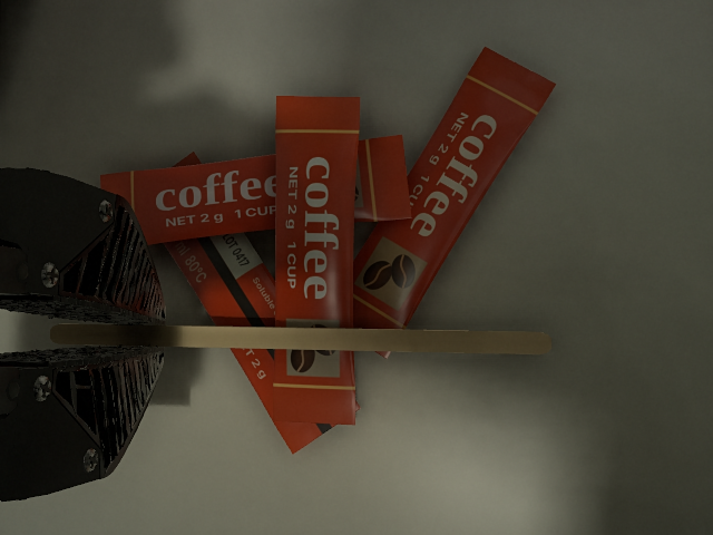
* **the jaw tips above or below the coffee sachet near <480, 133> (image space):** below
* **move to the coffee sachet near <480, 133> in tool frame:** 9.7 centimetres right / 6.1 centimetres up / 1.4 centimetres forward
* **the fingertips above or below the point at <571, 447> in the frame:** above
